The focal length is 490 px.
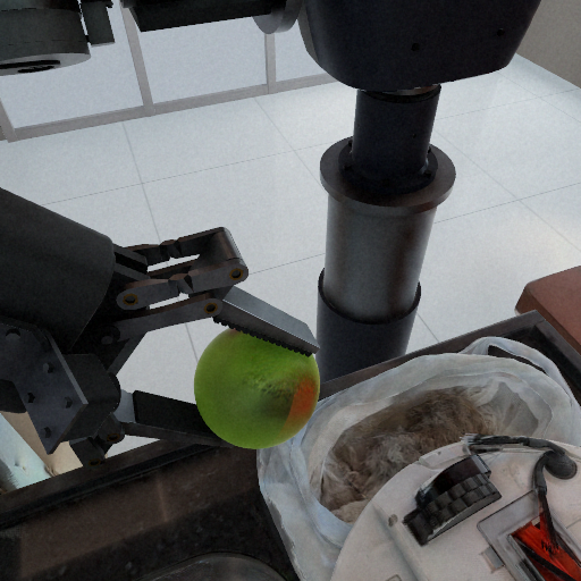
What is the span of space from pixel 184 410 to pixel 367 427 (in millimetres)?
321

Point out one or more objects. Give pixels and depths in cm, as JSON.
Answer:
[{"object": "green sphere", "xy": [234, 373], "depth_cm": 23.9}]

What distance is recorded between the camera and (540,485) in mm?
399

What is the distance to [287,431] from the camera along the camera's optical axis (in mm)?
248

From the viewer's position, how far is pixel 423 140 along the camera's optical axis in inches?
23.78

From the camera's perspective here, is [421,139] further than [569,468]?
Yes

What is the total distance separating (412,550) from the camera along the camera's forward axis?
0.380 m

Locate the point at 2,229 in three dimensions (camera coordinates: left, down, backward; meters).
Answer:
(0.095, -0.020, -0.161)

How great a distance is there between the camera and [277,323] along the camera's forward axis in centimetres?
23.9

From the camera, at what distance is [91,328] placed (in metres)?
0.203

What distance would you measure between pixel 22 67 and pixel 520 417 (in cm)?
57.8

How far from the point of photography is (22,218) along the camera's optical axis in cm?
16.8

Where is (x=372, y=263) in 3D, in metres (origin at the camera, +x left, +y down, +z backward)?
(-0.119, -0.039, -0.704)

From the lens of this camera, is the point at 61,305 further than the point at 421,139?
No

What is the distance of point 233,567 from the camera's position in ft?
1.593

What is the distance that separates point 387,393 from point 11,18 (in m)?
0.468

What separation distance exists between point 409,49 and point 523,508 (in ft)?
1.374

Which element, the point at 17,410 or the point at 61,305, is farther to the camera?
the point at 17,410
